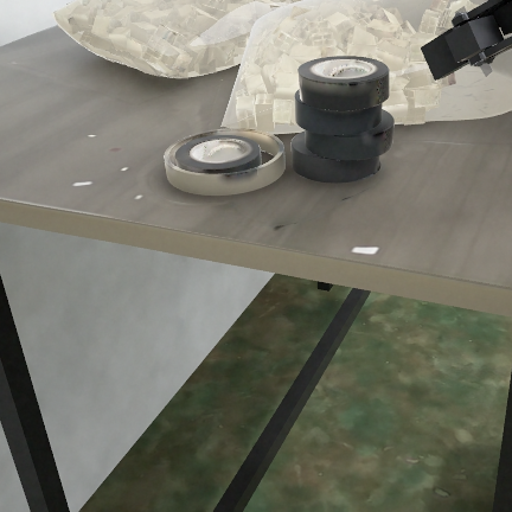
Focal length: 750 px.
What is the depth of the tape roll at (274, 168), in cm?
51.1
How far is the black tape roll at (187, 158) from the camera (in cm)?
52.1
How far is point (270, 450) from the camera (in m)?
1.103
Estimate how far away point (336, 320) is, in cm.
136.9
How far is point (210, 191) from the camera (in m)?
0.499
